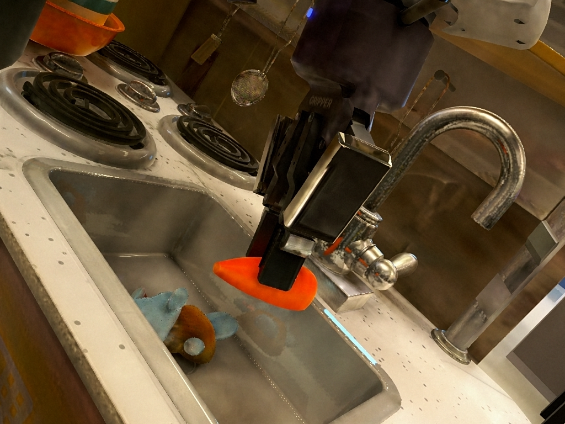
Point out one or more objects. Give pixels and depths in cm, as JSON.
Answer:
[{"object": "hob knob", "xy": [68, 64], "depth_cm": 48.0}, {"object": "faucet", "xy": [441, 125], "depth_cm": 37.8}, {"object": "tap lever", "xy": [387, 269], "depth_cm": 39.1}, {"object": "hanging kitchen utensil", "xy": [248, 84], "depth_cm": 58.5}, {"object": "orange toy carrot", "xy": [240, 269], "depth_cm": 29.4}]

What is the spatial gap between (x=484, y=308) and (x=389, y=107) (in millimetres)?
237

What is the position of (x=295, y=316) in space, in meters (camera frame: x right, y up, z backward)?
(0.010, -0.081, -0.382)

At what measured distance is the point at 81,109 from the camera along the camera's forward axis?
1.331 feet

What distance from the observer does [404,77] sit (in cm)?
26.9

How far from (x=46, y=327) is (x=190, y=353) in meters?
0.11

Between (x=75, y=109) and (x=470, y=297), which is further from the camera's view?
(x=470, y=297)

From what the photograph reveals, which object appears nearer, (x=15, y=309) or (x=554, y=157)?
(x=15, y=309)

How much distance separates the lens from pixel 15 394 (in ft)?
0.79

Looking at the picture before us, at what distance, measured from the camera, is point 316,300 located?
1.269 feet

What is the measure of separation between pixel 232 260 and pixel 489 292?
0.25m

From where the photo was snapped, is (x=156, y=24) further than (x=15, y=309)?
Yes

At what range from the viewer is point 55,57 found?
0.47 m

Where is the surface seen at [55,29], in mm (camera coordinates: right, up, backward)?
(-207, 166, -448)

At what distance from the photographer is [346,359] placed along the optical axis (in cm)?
35.7

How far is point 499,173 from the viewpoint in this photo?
460 millimetres

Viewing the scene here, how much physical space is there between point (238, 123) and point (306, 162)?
409 mm

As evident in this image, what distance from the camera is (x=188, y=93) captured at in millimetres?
727
